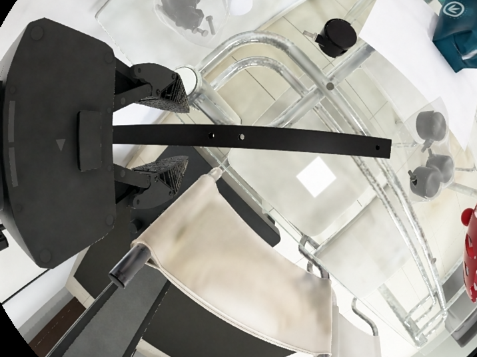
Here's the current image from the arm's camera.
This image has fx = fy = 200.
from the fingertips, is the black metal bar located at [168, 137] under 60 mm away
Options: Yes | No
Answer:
Yes
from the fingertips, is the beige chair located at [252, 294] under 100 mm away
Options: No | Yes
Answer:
No
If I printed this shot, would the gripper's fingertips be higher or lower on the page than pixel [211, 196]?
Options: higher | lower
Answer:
higher
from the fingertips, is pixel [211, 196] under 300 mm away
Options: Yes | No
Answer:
Yes
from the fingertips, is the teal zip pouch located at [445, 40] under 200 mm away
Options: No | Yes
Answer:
No
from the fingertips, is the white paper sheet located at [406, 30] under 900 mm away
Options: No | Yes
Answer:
Yes
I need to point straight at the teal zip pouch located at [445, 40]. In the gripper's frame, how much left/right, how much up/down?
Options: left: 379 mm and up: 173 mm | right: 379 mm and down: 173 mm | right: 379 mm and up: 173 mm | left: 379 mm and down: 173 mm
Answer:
right: 379 mm and up: 173 mm
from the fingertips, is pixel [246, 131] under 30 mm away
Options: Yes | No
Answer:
No
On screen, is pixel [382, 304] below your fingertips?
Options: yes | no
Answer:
yes
